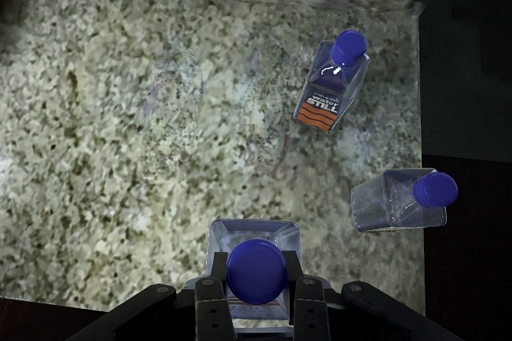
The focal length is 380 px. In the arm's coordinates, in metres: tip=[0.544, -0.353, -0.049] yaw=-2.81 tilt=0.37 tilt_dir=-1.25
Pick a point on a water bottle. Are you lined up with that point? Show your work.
Water bottle: pixel (372, 208)
Spot straight below the gripper: (254, 266)
Offset right in the image ≈ 0.139 m
Offset up in the image ≈ 0.053 m
Image right, in the arm's axes = (cos(yaw), sin(yaw)) = (cos(-2.81), sin(-2.81)) = (-0.946, -0.326)
Image up, in the arm's axes = (-sin(yaw), cos(yaw)) = (0.326, -0.946)
Move = offset right * image right + offset up * image up = 0.139 * (-0.946, -0.326) + 0.053 * (0.326, -0.946) = (-0.114, -0.095) m
Target = tip + move = (0.544, -0.353) + (-0.114, -0.095) = (0.430, -0.448) m
Distance to move = sqrt((-0.114)^2 + (-0.095)^2) = 0.148 m
Lined up (within 0.02 m)? 0.148 >= 0.02, so no
